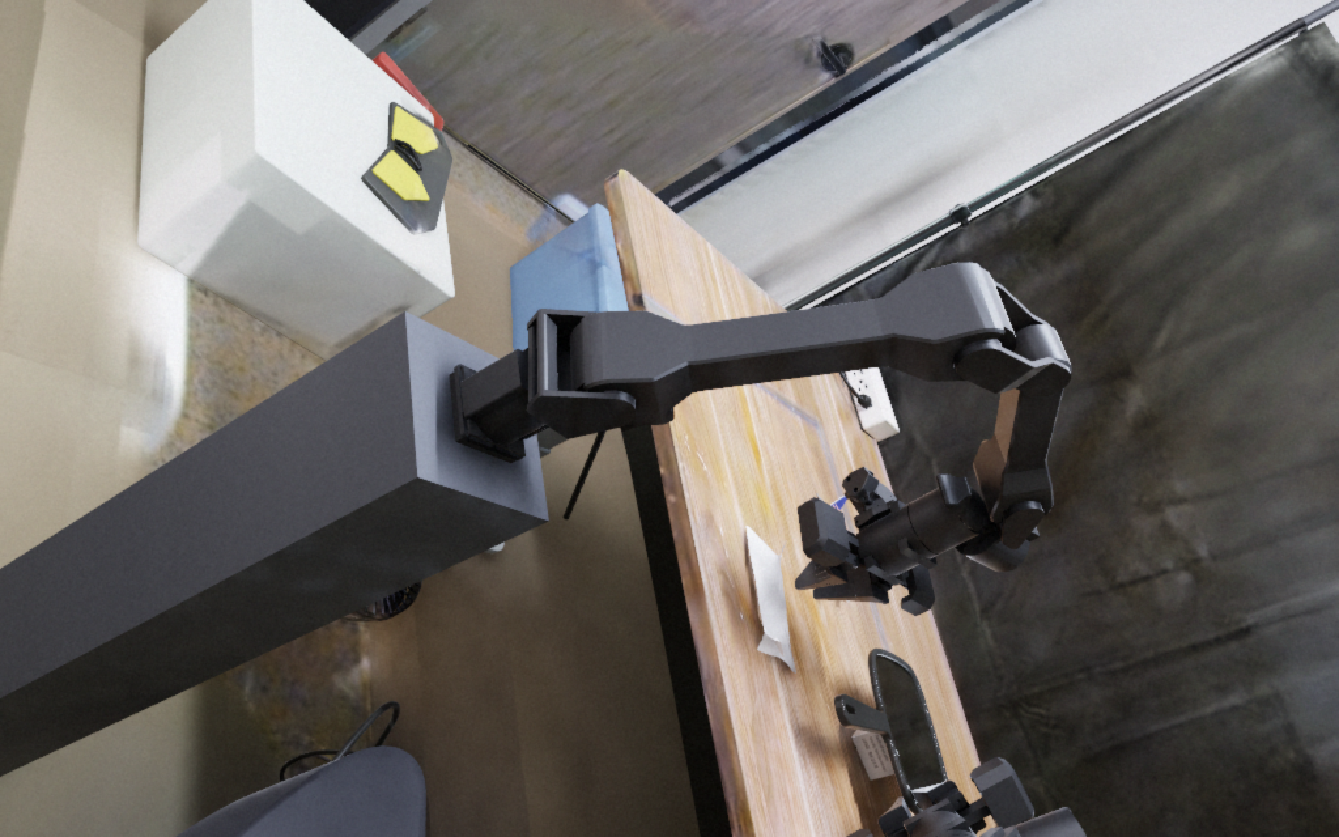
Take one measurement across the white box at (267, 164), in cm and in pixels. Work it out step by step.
True size ~ 70.5 cm
Endpoints: (147, 58), (432, 310)
Size in pixels = sqrt((432 - 147)**2 + (310 - 58)**2) = 380 px
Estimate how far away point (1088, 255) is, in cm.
158.2
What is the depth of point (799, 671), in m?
1.049
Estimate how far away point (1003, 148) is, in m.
2.576
